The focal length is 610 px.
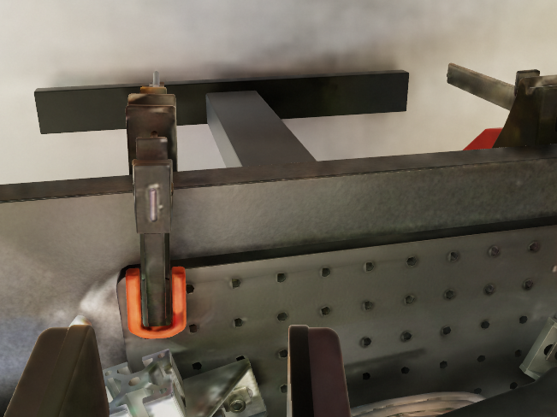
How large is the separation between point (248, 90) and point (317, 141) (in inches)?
7.14

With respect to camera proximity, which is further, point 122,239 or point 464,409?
point 464,409

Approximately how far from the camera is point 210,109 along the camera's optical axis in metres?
0.906

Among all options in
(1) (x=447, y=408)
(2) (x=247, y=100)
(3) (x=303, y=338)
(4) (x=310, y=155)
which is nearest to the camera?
(3) (x=303, y=338)

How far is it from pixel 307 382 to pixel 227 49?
0.976 meters

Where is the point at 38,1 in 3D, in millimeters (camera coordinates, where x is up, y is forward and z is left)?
(319, 921, 368)

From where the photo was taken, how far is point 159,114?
0.339m

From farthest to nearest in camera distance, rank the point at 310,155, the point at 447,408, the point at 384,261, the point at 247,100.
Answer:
1. the point at 247,100
2. the point at 310,155
3. the point at 447,408
4. the point at 384,261

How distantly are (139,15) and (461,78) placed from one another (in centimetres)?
60.8

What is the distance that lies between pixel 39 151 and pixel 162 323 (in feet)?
2.581

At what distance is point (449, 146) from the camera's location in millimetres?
1157

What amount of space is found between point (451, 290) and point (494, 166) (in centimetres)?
7.6

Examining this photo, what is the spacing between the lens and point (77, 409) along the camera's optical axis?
3.13 inches

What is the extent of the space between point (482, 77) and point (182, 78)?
2.040 ft

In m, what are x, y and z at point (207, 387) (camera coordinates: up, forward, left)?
(-0.100, 0.335, 0.040)

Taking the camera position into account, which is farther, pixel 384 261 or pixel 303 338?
pixel 384 261

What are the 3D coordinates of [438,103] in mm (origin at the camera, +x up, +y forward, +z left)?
(192, 1119, -293)

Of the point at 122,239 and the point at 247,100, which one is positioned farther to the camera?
the point at 247,100

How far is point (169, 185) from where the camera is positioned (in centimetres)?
26.8

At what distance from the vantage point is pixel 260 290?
33.5cm

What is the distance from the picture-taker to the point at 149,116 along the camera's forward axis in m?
0.338

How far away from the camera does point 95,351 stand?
8.8cm

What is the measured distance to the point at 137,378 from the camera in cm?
32.1
